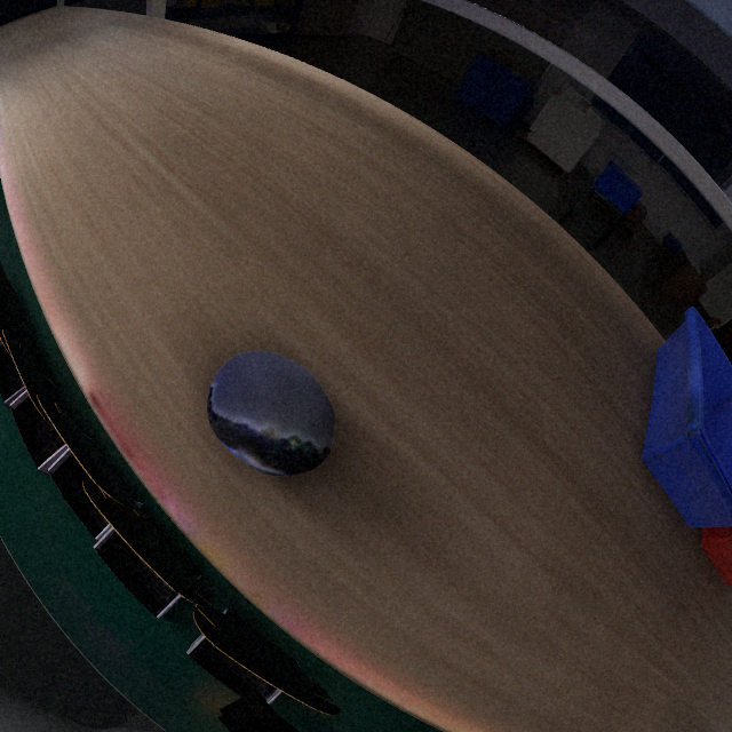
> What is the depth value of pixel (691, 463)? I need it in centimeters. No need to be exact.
18cm
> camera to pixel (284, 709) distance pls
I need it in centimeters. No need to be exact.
45cm
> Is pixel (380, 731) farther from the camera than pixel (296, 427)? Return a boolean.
true
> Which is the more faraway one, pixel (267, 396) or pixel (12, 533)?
pixel (12, 533)
